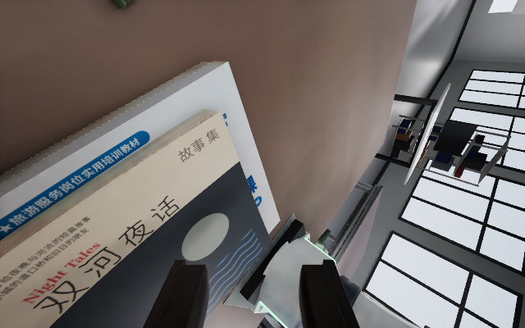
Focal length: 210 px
(1) State whether the surface at [114, 321] appears left or right of the gripper.
Solution: Left
(2) State whether the white book located at [67, 164] appears left or right of the gripper.
Solution: Left
(3) State whether the surface at [118, 172] appears left or right of the gripper.
Solution: Left
(4) State whether the surface at [139, 175] appears left or right of the gripper.
Solution: Left
(5) As seen by the hand camera, should the hand move up or down to line up on the white book located at [67, 164]?
Solution: Up
(6) what is distance of the white book located at [67, 164] to the camera
Answer in cm.
Solution: 10.8cm
(7) Looking down the gripper's axis, how far ahead of the tips is the surface at [114, 321] (cm)?
Solution: 1.6cm
